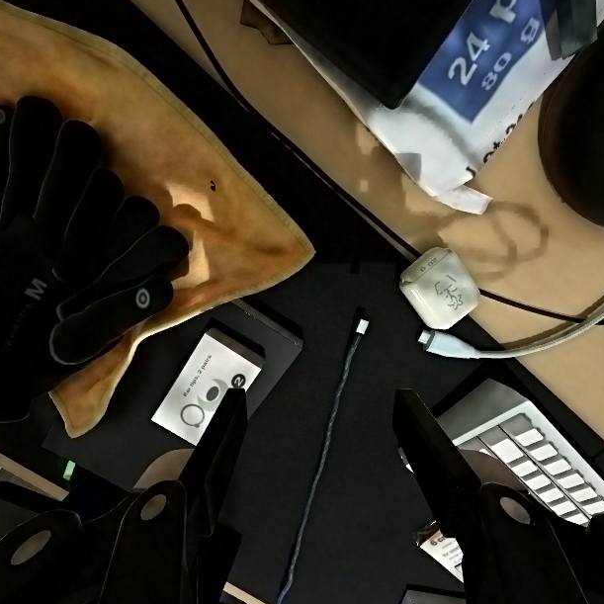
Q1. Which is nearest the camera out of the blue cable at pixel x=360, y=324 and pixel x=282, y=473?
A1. the blue cable at pixel x=360, y=324

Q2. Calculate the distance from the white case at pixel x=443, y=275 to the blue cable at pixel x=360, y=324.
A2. roughly 7.1 cm

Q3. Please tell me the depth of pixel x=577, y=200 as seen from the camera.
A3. roughly 14.6 cm

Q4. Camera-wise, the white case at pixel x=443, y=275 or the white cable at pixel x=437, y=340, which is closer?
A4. the white case

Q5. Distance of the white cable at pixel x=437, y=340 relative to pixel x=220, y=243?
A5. roughly 19.2 cm

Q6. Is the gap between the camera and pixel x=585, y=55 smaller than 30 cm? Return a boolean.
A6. true

